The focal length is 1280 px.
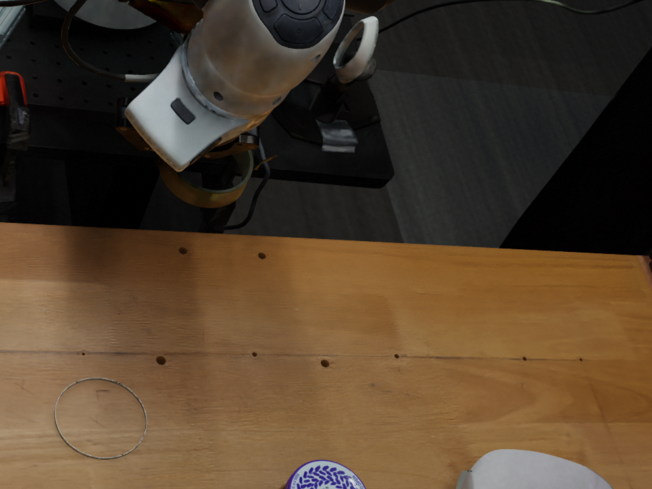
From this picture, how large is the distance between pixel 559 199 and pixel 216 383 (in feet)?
2.453

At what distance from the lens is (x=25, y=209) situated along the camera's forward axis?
7.581 ft

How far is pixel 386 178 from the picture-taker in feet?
4.675

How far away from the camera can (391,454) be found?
3.829 feet

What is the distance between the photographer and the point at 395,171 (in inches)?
107.08

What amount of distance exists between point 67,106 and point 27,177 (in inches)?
42.93

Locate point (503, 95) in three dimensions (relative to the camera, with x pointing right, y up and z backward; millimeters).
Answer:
(416, 350, -3019)

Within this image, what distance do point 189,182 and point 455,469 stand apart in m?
0.358

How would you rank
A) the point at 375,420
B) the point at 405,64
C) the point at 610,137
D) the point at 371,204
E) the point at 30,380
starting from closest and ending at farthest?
the point at 30,380 < the point at 375,420 < the point at 610,137 < the point at 371,204 < the point at 405,64

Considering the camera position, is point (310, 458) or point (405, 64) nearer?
point (310, 458)

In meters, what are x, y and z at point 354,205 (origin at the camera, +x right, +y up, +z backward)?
(0.058, 0.079, -2.612)

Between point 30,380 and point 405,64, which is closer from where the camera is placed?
point 30,380

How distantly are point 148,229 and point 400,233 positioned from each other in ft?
1.742

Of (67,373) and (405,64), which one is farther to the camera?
(405,64)

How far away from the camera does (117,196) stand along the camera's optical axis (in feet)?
6.588

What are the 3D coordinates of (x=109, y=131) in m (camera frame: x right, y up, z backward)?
(-0.224, 0.117, -1.323)

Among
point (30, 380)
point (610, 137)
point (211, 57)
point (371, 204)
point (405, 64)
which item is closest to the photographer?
point (211, 57)

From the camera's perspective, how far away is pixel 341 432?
116.3cm

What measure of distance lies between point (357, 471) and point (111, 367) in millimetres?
236

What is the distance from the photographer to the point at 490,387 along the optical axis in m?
1.260

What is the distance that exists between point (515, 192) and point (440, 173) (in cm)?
17.7

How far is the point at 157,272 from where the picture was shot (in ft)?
3.955

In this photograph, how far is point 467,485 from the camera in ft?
3.659
